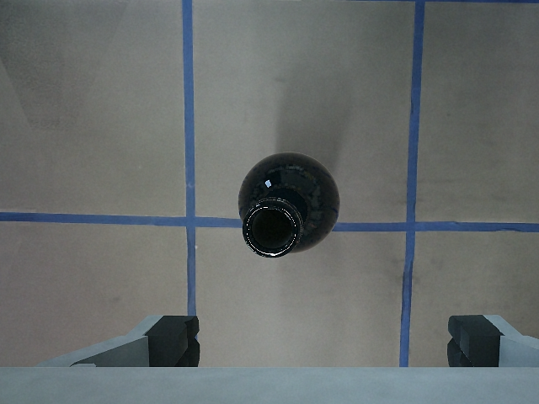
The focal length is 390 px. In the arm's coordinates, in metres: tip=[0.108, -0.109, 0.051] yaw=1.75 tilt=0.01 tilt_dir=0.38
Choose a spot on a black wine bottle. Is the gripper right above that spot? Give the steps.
Black wine bottle: at (290, 206)
Going straight down, the gripper lands at: (321, 240)
Gap right in the image ~ -0.014 m
Gap up in the image ~ 0.034 m
Image right, in the arm's axes = (cos(yaw), sin(yaw)) = (cos(1.75), sin(1.75)) = (-0.178, 0.984)
Image up, in the arm's axes = (-sin(yaw), cos(yaw)) = (-0.984, -0.178)
Move = gap right * image right + gap up * image up = -0.014 * (-0.178, 0.984) + 0.034 * (-0.984, -0.178) = (-0.031, -0.020) m
New position = tip + move = (0.108, -0.109) + (-0.031, -0.020) = (0.077, -0.129) m
Distance to move = sqrt((-0.031)**2 + (-0.020)**2) = 0.037 m
Lined up (within 0.02 m)? 0.037 >= 0.02, so no
